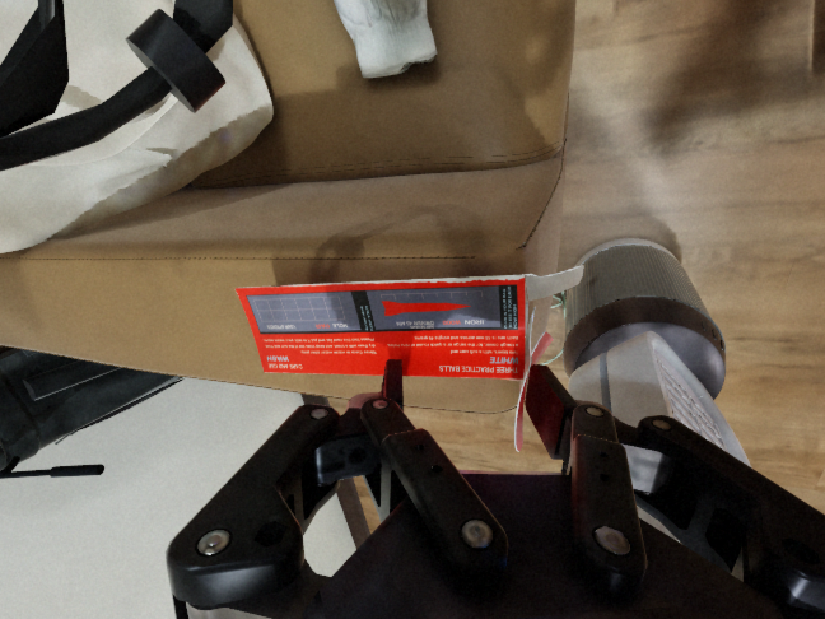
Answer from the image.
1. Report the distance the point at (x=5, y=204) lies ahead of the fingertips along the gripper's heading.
142 millimetres ahead.
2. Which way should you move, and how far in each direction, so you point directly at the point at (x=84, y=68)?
Just 250 millimetres to the left and 161 millimetres up.
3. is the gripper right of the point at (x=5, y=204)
yes
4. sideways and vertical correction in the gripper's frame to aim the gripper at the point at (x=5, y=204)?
The in-plane displacement from the gripper axis to the point at (x=5, y=204) amounts to 311 millimetres to the left and 71 millimetres up.
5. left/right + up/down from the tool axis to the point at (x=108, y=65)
Shift 239 millimetres to the left and 165 millimetres up.
